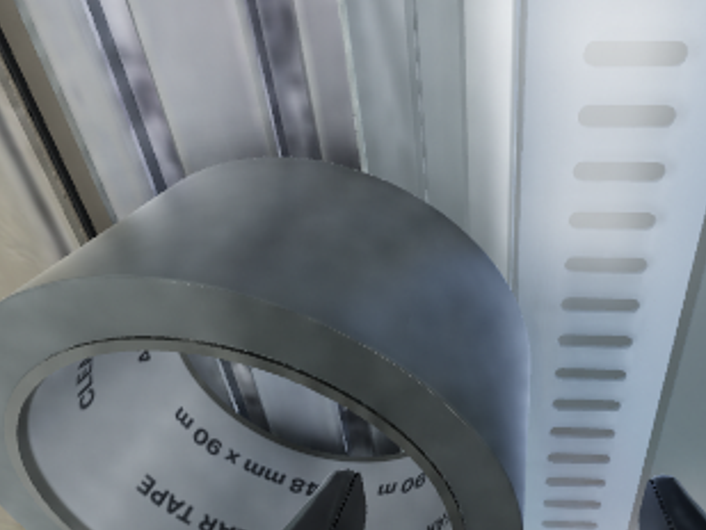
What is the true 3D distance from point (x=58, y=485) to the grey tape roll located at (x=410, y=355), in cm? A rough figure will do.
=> About 8 centimeters
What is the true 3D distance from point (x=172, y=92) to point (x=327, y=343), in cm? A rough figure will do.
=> About 7 centimeters
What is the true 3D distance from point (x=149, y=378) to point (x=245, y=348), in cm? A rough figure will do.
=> About 7 centimeters
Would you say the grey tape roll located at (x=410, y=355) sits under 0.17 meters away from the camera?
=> Yes
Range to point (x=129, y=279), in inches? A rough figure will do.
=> About 3 inches
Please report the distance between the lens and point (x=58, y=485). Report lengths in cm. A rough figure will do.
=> About 12 centimeters
